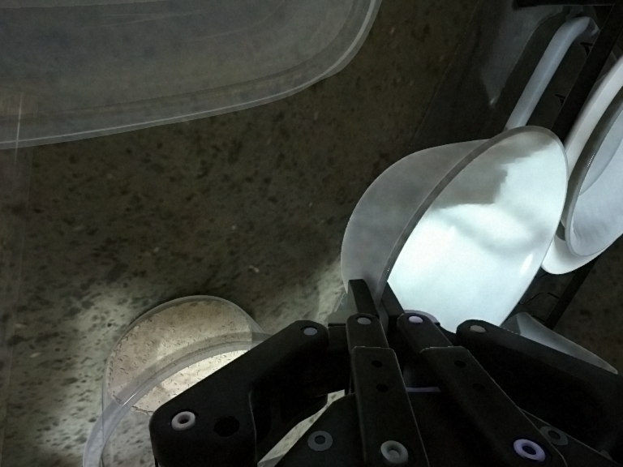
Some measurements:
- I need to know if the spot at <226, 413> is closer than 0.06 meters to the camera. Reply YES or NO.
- NO
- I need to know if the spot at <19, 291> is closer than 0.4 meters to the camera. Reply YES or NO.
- YES
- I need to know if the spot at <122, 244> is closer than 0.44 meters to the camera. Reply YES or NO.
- YES
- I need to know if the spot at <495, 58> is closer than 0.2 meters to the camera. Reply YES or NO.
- NO
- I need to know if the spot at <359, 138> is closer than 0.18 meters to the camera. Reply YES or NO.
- NO
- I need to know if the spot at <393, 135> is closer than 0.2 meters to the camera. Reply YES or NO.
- NO
